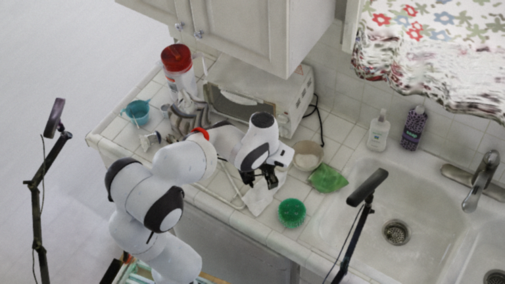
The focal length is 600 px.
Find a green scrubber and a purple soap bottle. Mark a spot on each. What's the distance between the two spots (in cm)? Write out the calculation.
Green scrubber: pixel (292, 215), depth ≈ 207.3 cm
Purple soap bottle: pixel (417, 116), depth ≈ 209.1 cm
Gap in the image plane ≈ 55.8 cm
Depth gap = 209.1 - 207.3 = 1.8 cm
Total distance = √(gap in the image plane² + depth gap²) = √(55.8² + 1.8²) = 55.8 cm
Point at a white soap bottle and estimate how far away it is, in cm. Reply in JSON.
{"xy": [379, 141], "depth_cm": 220.9}
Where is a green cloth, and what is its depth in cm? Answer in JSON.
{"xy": [319, 176], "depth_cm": 218.3}
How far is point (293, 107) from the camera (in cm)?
217.8
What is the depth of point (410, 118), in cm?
211.5
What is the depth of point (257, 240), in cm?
213.9
